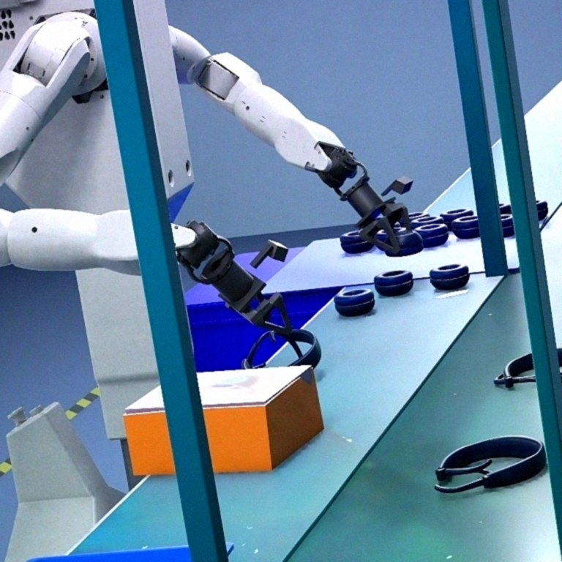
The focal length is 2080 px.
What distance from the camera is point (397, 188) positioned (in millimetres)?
4229

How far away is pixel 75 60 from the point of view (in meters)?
3.759

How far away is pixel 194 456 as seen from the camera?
240.2cm

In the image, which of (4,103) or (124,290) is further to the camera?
(124,290)

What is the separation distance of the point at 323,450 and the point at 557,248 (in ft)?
4.860

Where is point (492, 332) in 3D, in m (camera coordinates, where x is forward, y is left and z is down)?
(3.822, -0.389, 0.095)

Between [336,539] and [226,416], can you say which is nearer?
[336,539]

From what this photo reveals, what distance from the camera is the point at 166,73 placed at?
13.164ft

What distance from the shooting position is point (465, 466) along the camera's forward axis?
3000mm

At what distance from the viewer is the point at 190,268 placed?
11.353 feet

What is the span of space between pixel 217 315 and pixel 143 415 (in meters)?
1.378

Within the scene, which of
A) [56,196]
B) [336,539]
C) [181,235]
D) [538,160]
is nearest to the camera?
[336,539]

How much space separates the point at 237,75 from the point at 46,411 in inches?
34.39

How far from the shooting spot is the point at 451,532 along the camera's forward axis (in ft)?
8.904

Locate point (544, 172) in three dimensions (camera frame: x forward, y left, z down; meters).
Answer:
(5.587, -0.708, -0.293)

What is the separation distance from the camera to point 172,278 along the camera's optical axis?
236.7 centimetres

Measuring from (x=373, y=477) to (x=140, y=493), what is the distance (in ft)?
1.174
